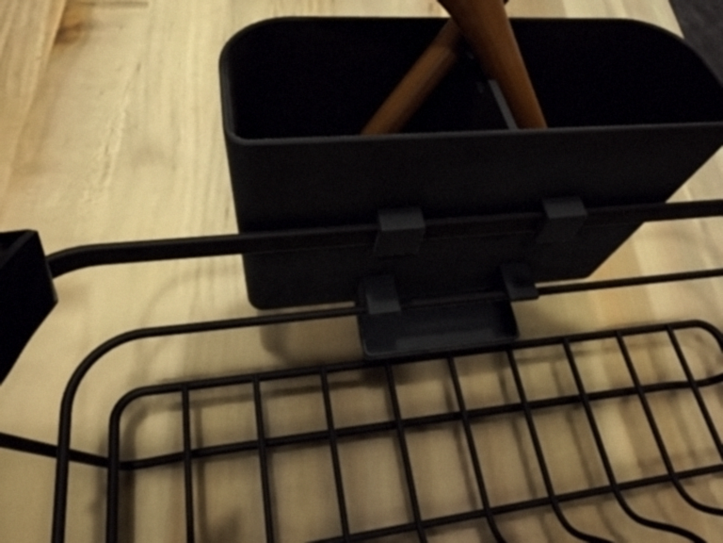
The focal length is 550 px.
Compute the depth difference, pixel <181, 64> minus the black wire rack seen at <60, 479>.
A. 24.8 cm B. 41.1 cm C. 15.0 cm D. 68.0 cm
C
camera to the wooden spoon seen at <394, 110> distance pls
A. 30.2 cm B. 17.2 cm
B
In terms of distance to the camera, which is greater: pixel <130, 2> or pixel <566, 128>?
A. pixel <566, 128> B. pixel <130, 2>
B
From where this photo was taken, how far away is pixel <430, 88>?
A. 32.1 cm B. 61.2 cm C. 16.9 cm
C
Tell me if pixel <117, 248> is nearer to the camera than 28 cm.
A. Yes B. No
A
